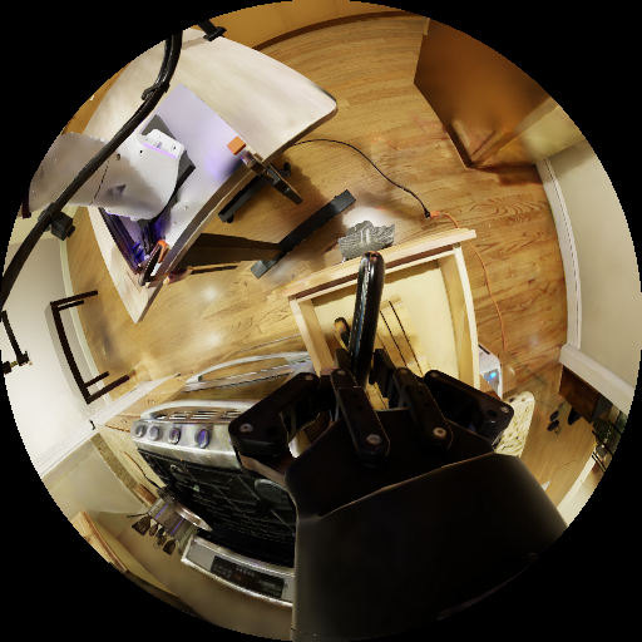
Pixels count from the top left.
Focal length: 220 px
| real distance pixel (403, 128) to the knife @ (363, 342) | 138.9 cm |
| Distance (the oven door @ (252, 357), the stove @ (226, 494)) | 46.7 cm |
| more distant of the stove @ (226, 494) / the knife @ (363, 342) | the stove |
